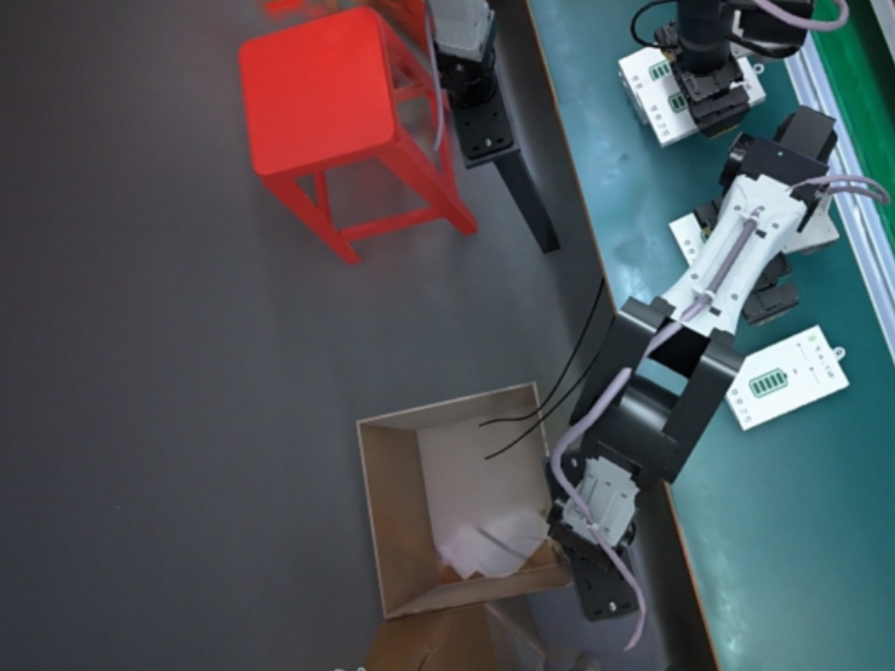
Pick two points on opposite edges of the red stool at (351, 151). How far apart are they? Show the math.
True size ≈ 45.3 cm
Edge pixels: (311, 21), (377, 234)
Apparent size = √((377 - 311)² + (234 - 21)²) = 223 px
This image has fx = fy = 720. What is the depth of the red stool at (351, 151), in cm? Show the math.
Distance from the camera = focal length × true size / apparent size = 720 × 45.3 / 223 = 146.3 cm
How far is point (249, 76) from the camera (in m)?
1.375
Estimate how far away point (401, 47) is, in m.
1.474
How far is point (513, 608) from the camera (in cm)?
147.5
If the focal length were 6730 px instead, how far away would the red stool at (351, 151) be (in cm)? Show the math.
Distance from the camera = focal length × true size / apparent size = 6730 × 45.3 / 223 = 1367.1 cm
